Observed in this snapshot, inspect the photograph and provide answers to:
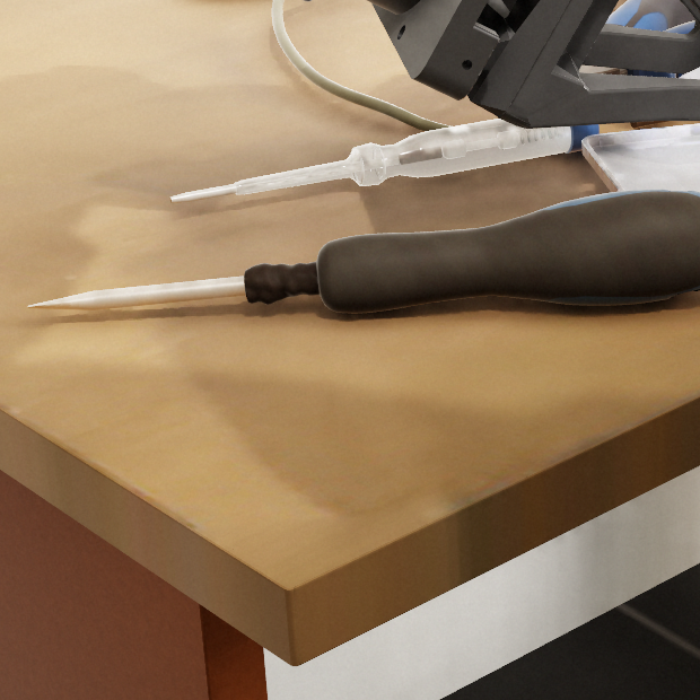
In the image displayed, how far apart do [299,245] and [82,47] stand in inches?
8.20

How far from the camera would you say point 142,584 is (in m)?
0.533

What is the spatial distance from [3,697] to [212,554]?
247mm

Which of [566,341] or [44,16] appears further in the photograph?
[44,16]

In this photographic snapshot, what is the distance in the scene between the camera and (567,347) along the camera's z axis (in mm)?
482

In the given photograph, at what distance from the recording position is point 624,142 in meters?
0.591

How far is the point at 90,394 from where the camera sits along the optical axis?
47.3 centimetres

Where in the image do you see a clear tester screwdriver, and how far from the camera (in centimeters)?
[430,162], 57.8 centimeters

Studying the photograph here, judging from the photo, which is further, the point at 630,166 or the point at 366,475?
the point at 630,166

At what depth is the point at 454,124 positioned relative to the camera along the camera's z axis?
627 millimetres

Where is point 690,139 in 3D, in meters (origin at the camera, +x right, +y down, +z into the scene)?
(0.098, -0.061, 0.592)

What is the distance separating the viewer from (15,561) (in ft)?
1.952

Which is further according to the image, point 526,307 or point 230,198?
point 230,198

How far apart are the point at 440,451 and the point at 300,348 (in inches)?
2.48

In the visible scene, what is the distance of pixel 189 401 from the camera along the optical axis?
467mm

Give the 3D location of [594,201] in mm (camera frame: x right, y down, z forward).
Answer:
(59, -36, 491)

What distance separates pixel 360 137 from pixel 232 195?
2.26 inches

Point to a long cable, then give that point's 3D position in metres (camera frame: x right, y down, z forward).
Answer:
[288,52], at (-0.020, -0.098, 0.674)

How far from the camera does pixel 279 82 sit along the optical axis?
674mm
